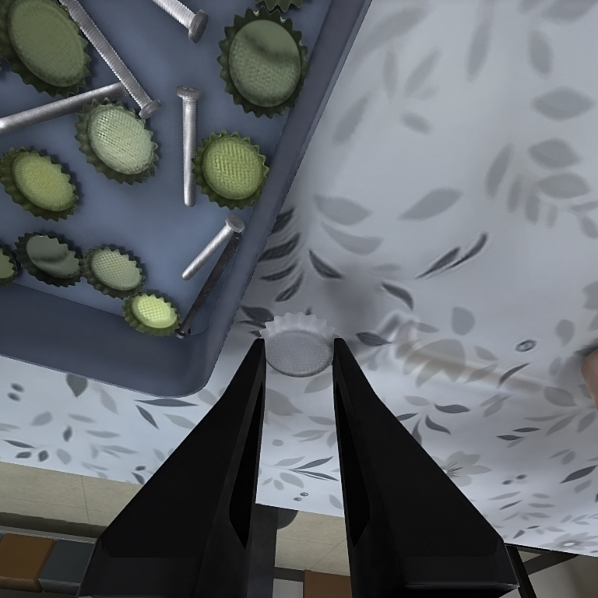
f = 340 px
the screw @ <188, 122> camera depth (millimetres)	129
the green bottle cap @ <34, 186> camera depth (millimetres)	152
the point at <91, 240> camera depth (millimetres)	169
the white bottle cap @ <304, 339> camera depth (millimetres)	123
